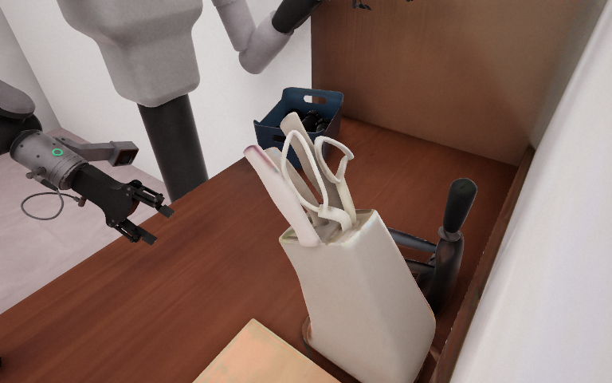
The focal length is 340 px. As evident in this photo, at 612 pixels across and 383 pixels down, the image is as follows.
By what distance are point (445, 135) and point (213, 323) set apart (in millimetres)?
710

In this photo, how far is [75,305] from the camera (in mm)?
549

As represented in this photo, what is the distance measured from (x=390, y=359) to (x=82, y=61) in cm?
219.3

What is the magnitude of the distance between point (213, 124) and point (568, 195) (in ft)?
4.65

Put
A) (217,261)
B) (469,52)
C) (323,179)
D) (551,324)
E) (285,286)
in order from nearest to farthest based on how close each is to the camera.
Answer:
1. (551,324)
2. (323,179)
3. (285,286)
4. (217,261)
5. (469,52)

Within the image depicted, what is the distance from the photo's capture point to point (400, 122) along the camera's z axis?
0.95m

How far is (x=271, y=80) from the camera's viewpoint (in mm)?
1146

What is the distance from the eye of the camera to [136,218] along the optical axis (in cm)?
183.3

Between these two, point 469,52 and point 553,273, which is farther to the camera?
point 469,52

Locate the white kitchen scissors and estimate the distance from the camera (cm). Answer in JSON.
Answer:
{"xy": [349, 219], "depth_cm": 37.0}

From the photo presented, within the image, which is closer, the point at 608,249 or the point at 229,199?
the point at 608,249

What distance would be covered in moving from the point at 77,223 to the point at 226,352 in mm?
1736

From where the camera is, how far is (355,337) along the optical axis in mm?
400

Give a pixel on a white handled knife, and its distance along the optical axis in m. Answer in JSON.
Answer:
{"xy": [304, 231], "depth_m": 0.367}

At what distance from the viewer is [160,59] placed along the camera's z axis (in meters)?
0.77

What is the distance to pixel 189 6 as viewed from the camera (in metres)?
0.76

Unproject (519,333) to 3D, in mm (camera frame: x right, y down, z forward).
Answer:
(98, 65, 159)

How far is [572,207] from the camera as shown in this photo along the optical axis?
0.16m

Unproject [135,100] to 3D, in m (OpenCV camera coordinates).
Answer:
(-0.401, -0.214, 0.810)
